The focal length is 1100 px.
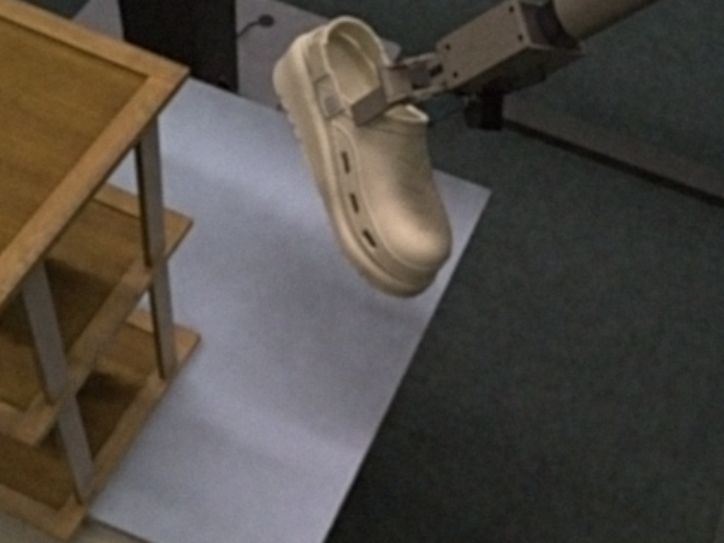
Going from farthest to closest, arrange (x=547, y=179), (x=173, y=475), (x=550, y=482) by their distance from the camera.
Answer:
(x=547, y=179)
(x=550, y=482)
(x=173, y=475)

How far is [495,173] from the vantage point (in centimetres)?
204.7

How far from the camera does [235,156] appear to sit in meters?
1.216

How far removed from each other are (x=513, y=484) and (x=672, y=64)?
3.341 feet

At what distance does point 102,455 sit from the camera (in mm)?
1002

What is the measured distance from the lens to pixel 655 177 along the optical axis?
204.5cm

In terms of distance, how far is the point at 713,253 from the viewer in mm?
1977

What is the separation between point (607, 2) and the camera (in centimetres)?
77.5

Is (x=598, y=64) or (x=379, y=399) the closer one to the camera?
(x=379, y=399)

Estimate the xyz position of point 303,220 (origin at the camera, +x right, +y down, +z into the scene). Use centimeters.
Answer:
(-6.1, -5.5, 117.3)

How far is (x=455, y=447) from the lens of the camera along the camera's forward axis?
173.0 centimetres

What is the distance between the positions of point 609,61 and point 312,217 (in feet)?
4.128

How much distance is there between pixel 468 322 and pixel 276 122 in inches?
28.32

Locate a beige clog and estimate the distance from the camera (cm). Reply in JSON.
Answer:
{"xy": [391, 230], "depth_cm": 90.7}

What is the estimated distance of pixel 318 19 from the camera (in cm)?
181.7

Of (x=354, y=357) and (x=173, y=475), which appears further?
(x=354, y=357)

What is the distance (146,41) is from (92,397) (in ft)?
2.140

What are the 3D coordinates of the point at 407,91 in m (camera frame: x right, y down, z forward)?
(0.036, -0.144, 0.875)
